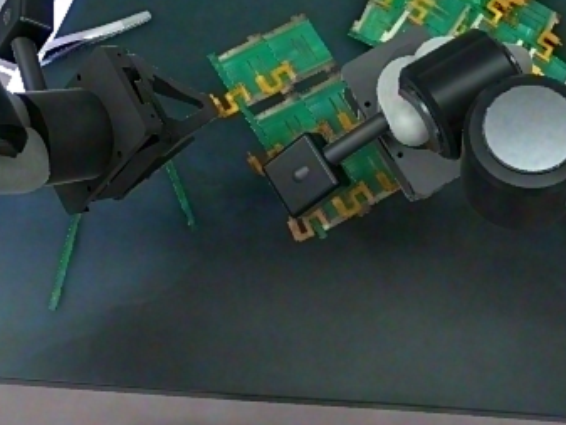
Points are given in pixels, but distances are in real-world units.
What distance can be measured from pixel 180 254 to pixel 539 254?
29.3 centimetres

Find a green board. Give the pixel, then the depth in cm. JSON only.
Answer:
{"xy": [277, 121], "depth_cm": 70.3}

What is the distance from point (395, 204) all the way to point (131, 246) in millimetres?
214

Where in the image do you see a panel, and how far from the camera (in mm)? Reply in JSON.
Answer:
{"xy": [375, 14], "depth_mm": 816}

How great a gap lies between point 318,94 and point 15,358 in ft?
0.964

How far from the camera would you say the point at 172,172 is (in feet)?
2.504

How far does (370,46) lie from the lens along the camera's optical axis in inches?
32.35

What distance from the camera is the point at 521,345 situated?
2.444ft

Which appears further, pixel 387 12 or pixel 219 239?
pixel 387 12

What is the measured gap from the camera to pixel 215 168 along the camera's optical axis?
0.771 meters

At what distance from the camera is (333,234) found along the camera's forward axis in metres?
0.761

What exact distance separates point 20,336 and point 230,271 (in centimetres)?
16.1

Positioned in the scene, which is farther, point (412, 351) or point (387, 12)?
point (387, 12)

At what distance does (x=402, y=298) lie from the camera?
0.749 metres

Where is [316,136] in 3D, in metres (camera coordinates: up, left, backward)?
(0.048, -0.021, -0.599)

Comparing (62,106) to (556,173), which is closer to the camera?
(556,173)

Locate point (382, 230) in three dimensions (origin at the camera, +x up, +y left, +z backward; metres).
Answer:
(-0.015, -0.081, -0.766)

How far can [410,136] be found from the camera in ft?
1.641

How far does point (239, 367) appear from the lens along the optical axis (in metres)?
0.720
